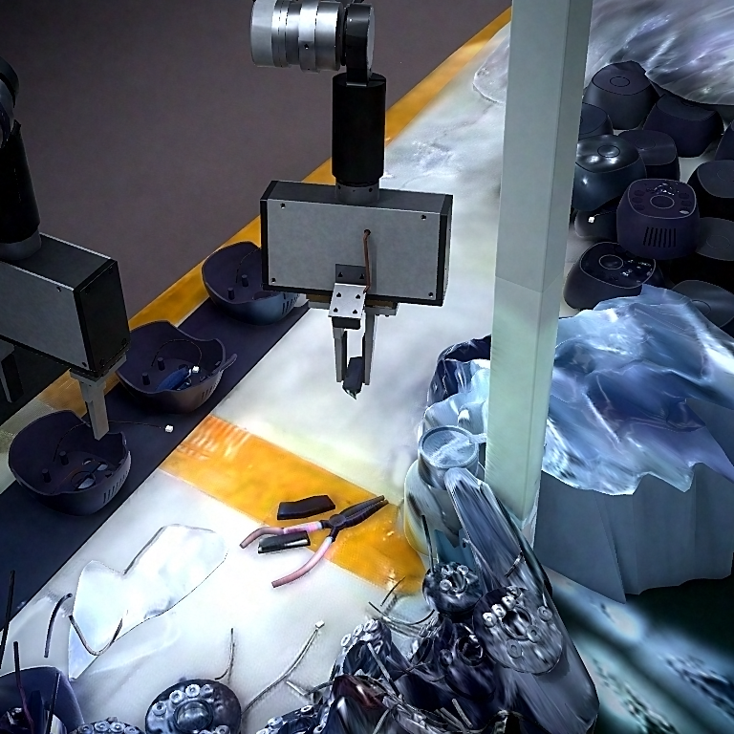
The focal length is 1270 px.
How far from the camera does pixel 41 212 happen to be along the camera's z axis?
2.720 m

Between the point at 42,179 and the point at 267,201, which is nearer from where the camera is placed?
the point at 267,201

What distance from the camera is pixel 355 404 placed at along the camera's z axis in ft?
3.896

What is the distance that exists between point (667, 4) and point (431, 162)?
0.414 m

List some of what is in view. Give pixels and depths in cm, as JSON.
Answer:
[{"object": "tall square post", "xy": [545, 25], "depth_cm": 70.9}]

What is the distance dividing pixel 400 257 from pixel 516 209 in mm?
247

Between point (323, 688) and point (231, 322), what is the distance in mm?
439

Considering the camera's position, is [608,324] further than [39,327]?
Yes

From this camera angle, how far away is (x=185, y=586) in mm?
1030

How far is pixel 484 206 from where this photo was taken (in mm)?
1422

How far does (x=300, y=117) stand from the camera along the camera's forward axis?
2992 mm

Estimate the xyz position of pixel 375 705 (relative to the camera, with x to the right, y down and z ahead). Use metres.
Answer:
(0.006, 0.233, 0.877)

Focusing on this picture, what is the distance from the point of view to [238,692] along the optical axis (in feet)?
3.139

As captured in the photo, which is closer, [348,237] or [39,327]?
[39,327]

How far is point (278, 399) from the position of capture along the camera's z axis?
1.194 m

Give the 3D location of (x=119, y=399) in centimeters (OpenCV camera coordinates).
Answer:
(-23.2, 3.1, 119.3)

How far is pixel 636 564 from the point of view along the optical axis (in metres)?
1.000

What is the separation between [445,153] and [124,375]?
0.516 metres
